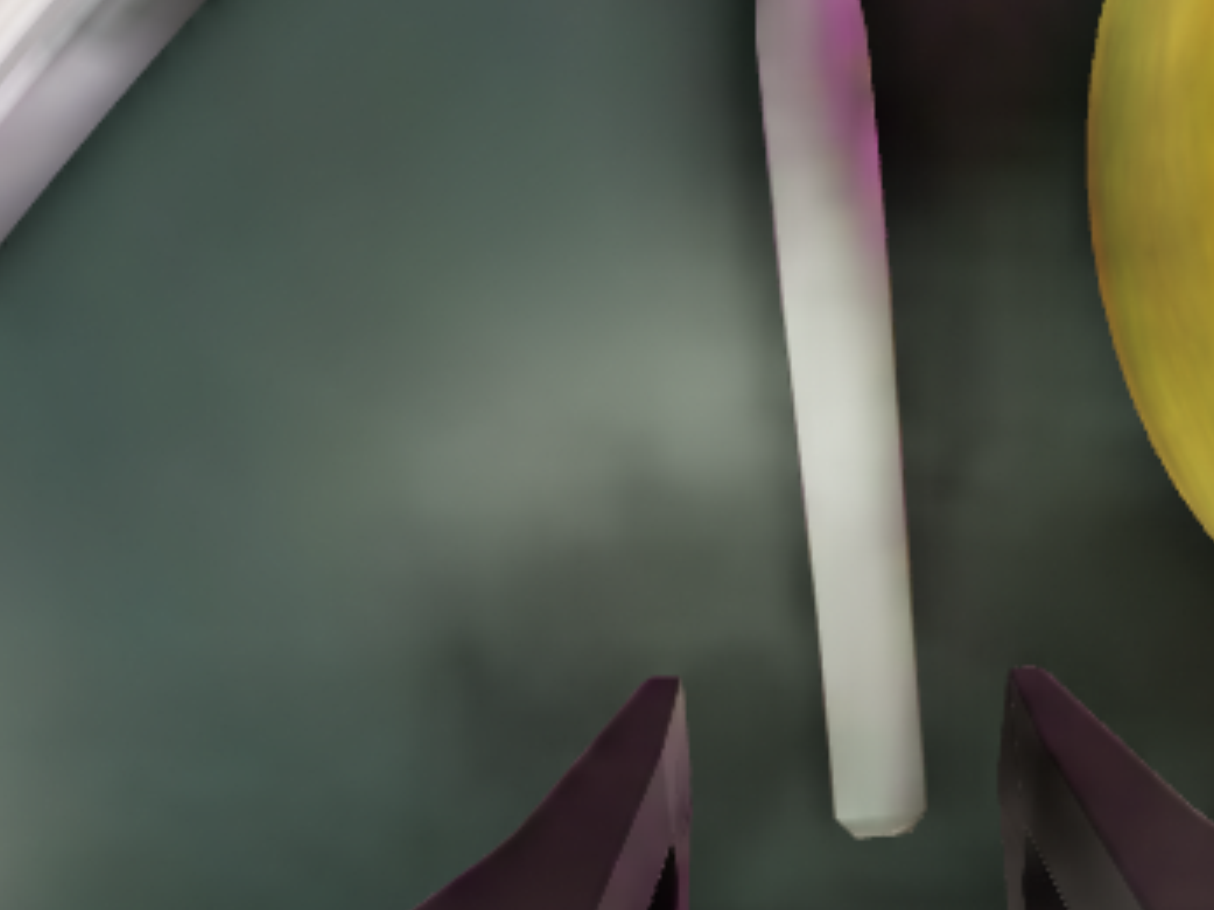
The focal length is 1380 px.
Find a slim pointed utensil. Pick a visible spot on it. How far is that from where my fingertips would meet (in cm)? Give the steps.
Where the fingertips would meet: pixel (845, 726), depth ≈ 11.6 cm
Slim pointed utensil: pixel (890, 729), depth ≈ 13.7 cm
Forward = object depth - fingertip depth = 13.7 - 11.6 = 2.1 cm
Right of the fingertips ≈ 0.6 cm
Down from the fingertips ≈ 0.7 cm
Straight-line distance = √(forward² + right² + down²) = √(2.1² + 0.6² + 0.7²) = 2.3 cm
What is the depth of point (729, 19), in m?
0.140
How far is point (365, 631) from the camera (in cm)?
14.1
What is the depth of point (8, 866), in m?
0.143
